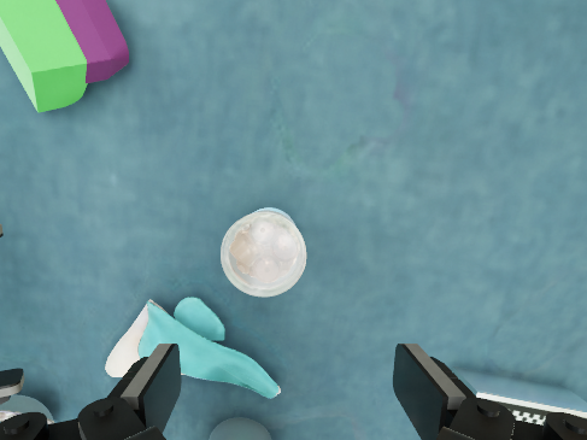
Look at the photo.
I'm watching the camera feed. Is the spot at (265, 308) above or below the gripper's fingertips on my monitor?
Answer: above
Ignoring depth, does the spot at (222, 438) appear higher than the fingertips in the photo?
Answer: no
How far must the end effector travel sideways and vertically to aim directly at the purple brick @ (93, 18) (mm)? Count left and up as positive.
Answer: 139, 190
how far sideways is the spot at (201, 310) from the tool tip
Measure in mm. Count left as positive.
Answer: 73
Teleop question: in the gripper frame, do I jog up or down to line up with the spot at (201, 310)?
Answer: down
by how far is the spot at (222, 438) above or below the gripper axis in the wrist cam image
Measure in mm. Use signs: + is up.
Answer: -174
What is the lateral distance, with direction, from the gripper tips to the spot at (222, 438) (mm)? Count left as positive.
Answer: 56
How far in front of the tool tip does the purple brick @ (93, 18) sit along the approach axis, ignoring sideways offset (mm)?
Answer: 162
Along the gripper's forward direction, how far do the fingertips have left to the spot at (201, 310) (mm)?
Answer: 176
